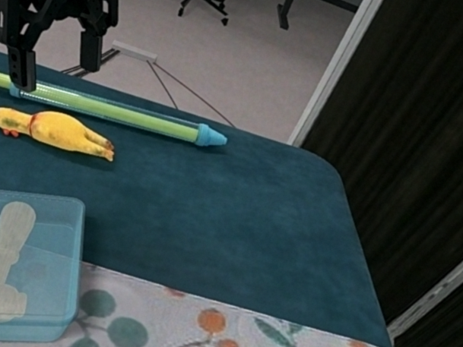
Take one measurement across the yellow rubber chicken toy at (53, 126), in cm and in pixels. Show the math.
Physical size: about 4.0 cm
Endpoints: (49, 144), (57, 112)
Size in the image = sqrt((57 - 49)^2 + (144 - 112)^2) = 33 px
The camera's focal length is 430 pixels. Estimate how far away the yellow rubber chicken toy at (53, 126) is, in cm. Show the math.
Distance from the camera = focal length * physical size / size in the image = 430 * 4.0 / 33 = 52.1 cm
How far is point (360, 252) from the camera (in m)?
0.581
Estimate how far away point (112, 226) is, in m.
0.473
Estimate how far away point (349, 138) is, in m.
0.788
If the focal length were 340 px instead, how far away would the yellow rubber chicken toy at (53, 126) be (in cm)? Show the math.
Distance from the camera = focal length * physical size / size in the image = 340 * 4.0 / 33 = 41.2 cm
